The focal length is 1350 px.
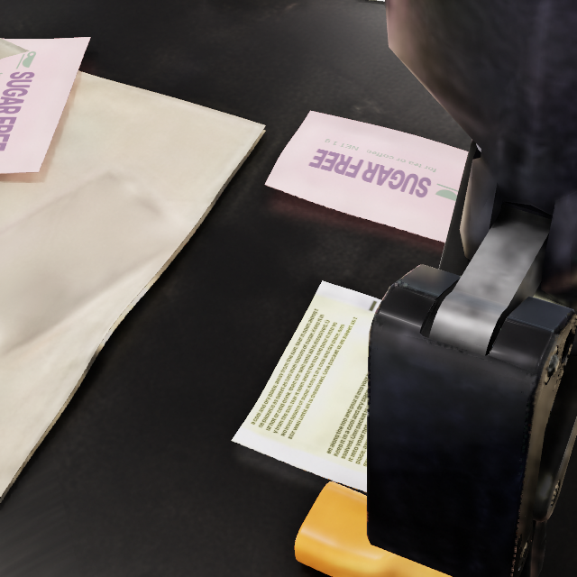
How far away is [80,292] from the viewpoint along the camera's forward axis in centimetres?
36.9

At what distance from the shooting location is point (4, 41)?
436 millimetres

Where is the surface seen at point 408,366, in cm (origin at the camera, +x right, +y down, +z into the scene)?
(1.8, 1.2, 20.4)

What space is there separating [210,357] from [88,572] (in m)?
0.067

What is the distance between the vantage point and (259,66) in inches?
16.93

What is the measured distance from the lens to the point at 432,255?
374 mm

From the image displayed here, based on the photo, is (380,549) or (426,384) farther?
(380,549)

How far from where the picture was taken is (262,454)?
33.5cm

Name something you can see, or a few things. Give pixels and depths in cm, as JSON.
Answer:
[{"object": "pink sweetener sachet", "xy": [413, 196], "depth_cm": 38.4}]

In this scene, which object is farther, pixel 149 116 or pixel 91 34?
pixel 91 34

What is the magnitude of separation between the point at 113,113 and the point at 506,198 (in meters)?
0.220

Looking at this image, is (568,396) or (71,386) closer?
(568,396)

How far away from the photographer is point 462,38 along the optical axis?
0.656ft

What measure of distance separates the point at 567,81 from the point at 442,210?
18.7cm

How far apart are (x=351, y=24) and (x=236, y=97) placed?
0.161 ft

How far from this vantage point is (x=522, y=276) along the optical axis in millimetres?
209

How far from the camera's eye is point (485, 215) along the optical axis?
0.715 ft

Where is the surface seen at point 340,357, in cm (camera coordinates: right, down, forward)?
(1.3, 1.8, 34.9)
